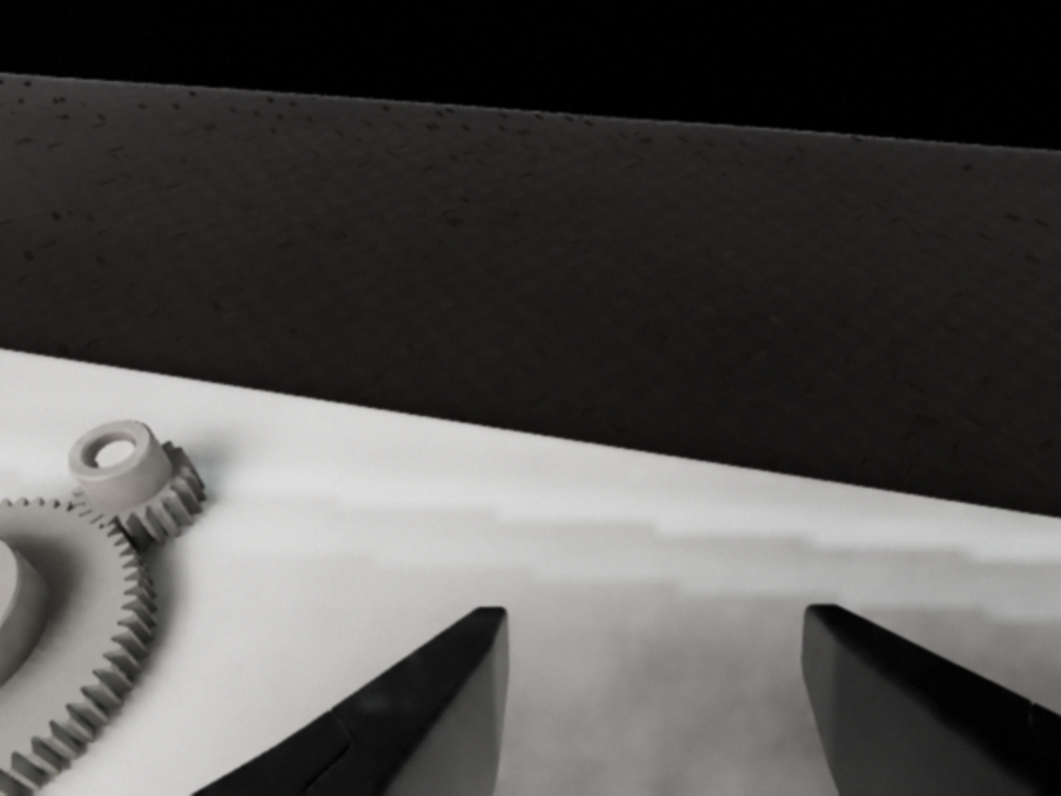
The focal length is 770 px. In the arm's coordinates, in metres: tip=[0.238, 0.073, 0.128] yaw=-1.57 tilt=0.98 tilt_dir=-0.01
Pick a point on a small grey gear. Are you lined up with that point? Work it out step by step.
Small grey gear: pixel (150, 478)
Where the gripper would land if it went straight down: (639, 747)
Gap right in the image ≈ -0.098 m
Gap up in the image ≈ 0.047 m
Image right, in the arm's axes = (cos(yaw), sin(yaw)) = (cos(-1.57), sin(-1.57)) = (0.001, -1.000)
Image up, in the arm's axes = (-sin(yaw), cos(yaw)) = (1.000, 0.001)
Move = gap right · image right + gap up · image up = -0.098 · (0.001, -1.000) + 0.047 · (1.000, 0.001) = (0.047, 0.098) m
New position = tip + move = (0.238, 0.073) + (0.047, 0.098) = (0.285, 0.171) m
Distance to move = √(0.047² + 0.098²) = 0.109 m
Lined up (within 0.02 m)? 0.109 ≥ 0.02, so no
